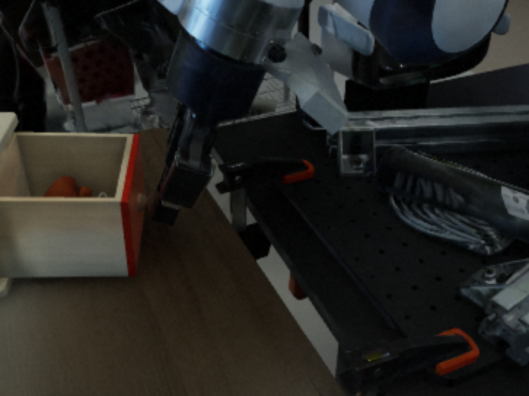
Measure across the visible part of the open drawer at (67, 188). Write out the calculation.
True span: about 14.1 cm
Opposite edges: (67, 132), (67, 276)
Apparent span = 276 - 132 = 144 px
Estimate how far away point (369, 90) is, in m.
0.669
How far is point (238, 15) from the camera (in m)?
0.384
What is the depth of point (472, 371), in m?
0.402
